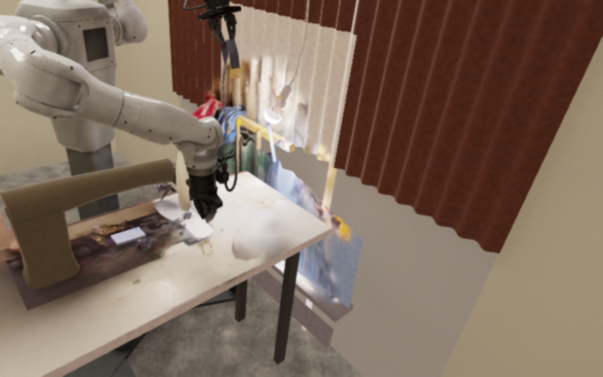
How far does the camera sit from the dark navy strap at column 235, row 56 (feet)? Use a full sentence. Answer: The depth of the dark navy strap at column 235, row 56 is 4 ft.
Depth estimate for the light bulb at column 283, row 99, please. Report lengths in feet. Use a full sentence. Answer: In camera coordinates, the light bulb at column 283, row 99 has a depth of 4 ft.
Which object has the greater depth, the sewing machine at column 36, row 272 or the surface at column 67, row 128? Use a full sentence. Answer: Between the sewing machine at column 36, row 272 and the surface at column 67, row 128, the one lying at greater depth is the surface at column 67, row 128.
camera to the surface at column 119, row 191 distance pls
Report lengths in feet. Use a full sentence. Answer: The surface at column 119, row 191 is at a depth of 3 ft.
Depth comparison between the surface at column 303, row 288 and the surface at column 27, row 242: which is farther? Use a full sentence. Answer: Of the surface at column 303, row 288 and the surface at column 27, row 242, the camera is farther from the surface at column 303, row 288.
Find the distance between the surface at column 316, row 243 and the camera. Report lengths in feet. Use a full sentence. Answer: The camera sees the surface at column 316, row 243 at a depth of 5 ft.
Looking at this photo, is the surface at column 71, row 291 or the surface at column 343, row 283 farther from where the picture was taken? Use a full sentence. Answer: Of the surface at column 71, row 291 and the surface at column 343, row 283, the more remote from the camera is the surface at column 343, row 283.
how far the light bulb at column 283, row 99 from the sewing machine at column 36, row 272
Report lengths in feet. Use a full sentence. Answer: The light bulb at column 283, row 99 and the sewing machine at column 36, row 272 sit about 3 ft from each other.
